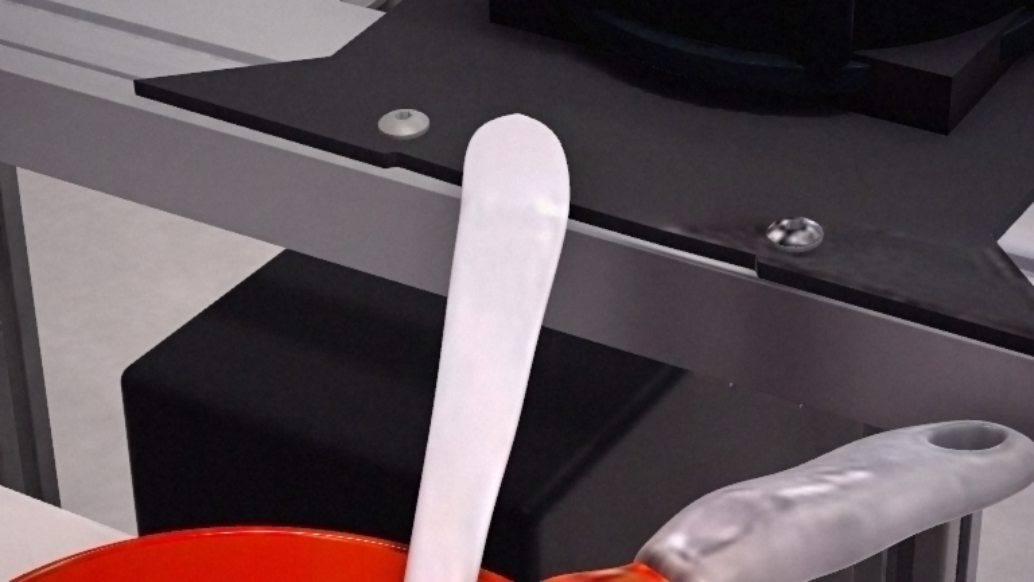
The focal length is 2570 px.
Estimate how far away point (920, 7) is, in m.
0.410
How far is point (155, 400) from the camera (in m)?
0.679
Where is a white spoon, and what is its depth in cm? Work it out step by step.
Pixel: (474, 357)
Edges: (441, 344), (533, 357)
Size in pixels = sqrt((533 - 441)^2 + (357 - 344)^2) = 93 px
Real size: about 1.3 cm
Depth = focal length * real size / size in pixels = 2570 * 1.3 / 93 = 35.9 cm
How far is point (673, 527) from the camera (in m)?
0.335
